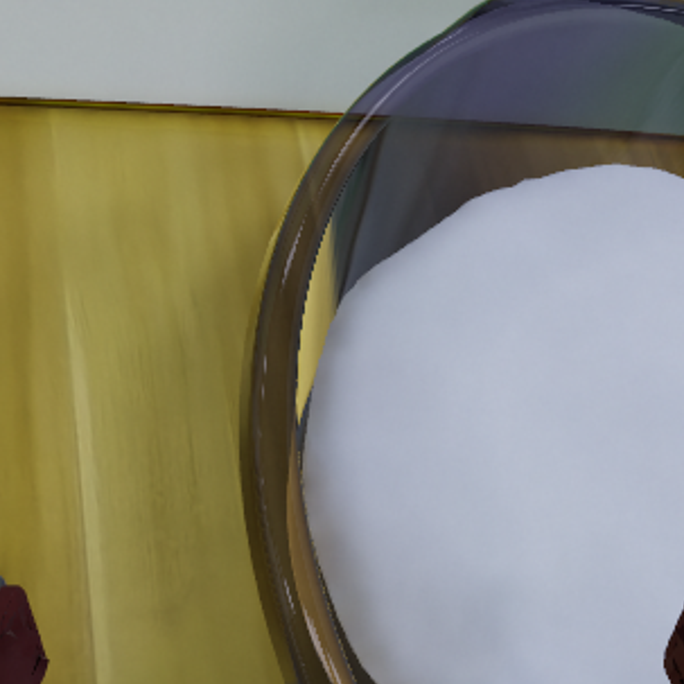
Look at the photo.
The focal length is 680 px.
depth from camera for the spot at pixel (567, 208)
(Unit: millimetres) Answer: approximately 313 mm
Depth of the spot at pixel (396, 597) from the viewer? (Unit: millimetres) Answer: approximately 195 mm
Looking at this photo, would you say the spot at pixel (213, 50) is nearer to the camera than the spot at pixel (678, 601)? (Y/N) Answer: N
the camera and the spot at pixel (445, 398) more than 500 mm apart? (Y/N) Answer: N
Find which of the spot at pixel (120, 55) and the spot at pixel (351, 588) lies farther from the camera. Answer: the spot at pixel (120, 55)
How far apart are the spot at pixel (678, 601) and the spot at pixel (213, 50) in real space, point to point? (Unit: millimetres) Answer: approximately 330 mm
